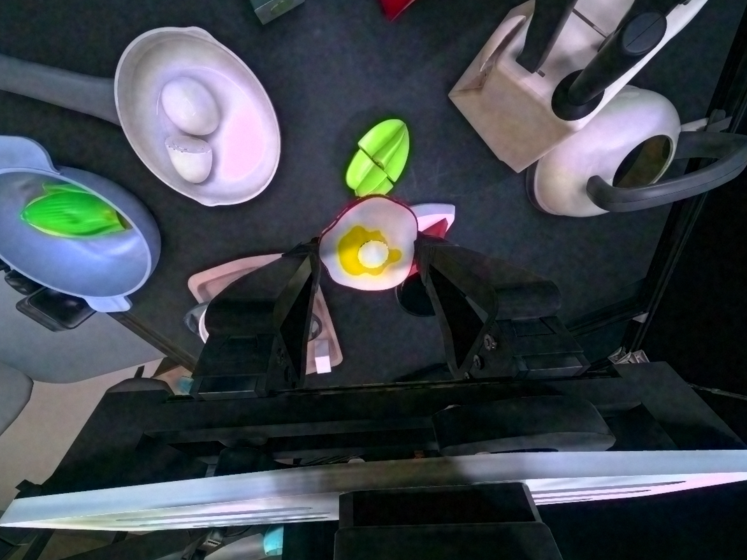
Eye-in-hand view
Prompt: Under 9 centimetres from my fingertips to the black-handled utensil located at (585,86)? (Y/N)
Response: N.

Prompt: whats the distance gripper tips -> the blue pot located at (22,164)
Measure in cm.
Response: 25.7 centimetres.

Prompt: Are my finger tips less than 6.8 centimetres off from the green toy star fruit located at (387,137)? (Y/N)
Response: N.

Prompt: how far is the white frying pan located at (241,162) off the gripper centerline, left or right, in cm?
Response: Left by 11.1 centimetres.

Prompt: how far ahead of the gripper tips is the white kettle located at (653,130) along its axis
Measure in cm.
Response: 12.1 centimetres.

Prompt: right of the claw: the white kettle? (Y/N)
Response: Y.

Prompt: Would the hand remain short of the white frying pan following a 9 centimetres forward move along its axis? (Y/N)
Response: Y.

